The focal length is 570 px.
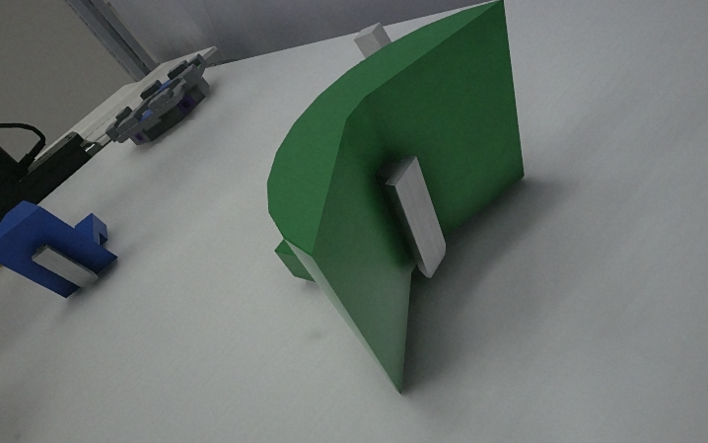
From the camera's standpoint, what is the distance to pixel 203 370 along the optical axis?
0.591ft

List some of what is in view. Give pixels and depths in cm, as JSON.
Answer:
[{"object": "blue wedge block", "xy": [47, 248], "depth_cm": 27.9}, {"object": "green curved segment", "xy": [451, 100], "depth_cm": 13.1}]

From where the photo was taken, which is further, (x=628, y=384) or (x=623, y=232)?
(x=623, y=232)

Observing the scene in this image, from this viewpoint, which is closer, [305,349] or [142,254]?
[305,349]

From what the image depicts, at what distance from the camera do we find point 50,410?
222mm

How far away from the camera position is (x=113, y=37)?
2.906 feet

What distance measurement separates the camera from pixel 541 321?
11.9 centimetres

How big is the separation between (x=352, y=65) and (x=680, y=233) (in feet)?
0.797

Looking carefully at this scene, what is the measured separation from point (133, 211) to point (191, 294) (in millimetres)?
166

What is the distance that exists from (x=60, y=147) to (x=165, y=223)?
1.329 feet

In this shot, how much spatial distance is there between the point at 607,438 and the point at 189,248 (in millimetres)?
209

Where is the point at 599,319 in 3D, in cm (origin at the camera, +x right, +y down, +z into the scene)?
(4.8, 1.9, 11.2)

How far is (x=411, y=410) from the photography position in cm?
12.1

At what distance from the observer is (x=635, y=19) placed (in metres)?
0.188

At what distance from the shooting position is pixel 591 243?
0.418 feet

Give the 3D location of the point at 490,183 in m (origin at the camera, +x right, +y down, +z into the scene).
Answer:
(0.037, -0.010, 0.153)

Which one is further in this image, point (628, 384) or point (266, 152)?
point (266, 152)

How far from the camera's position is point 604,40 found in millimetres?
188
